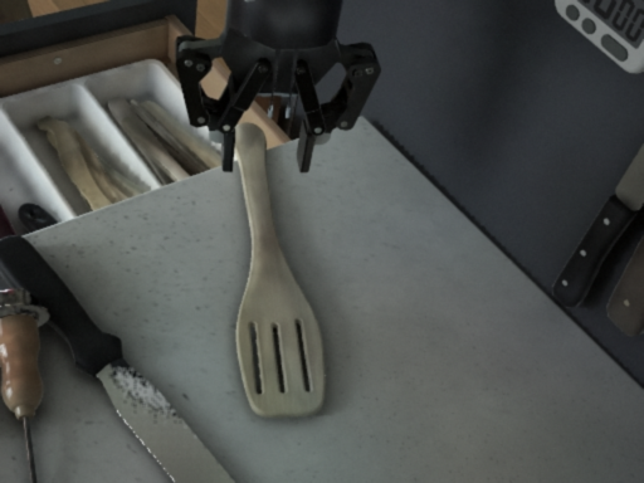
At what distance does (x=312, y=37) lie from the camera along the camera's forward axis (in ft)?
1.752

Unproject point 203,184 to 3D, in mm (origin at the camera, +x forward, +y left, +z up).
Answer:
(712, 99, 48)

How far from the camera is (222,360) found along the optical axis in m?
0.598

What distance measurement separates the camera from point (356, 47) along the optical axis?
0.595 m

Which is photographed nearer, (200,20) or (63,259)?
(63,259)

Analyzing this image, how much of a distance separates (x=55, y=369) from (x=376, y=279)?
0.822 feet

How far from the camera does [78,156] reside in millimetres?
881

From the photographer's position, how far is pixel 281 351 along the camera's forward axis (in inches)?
23.67

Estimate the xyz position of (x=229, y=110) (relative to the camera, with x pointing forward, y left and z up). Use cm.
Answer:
(59.1, 6.4, 9.1)

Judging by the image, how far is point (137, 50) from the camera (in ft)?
3.210

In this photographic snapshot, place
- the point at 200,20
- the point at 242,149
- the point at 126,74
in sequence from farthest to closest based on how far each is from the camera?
the point at 200,20
the point at 126,74
the point at 242,149

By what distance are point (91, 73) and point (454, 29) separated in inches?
18.02

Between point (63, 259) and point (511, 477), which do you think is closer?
point (511, 477)

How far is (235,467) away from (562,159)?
1.074ft

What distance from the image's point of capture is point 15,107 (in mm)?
910

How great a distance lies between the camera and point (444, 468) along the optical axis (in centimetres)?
57.0

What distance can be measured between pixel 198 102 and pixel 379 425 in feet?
0.833
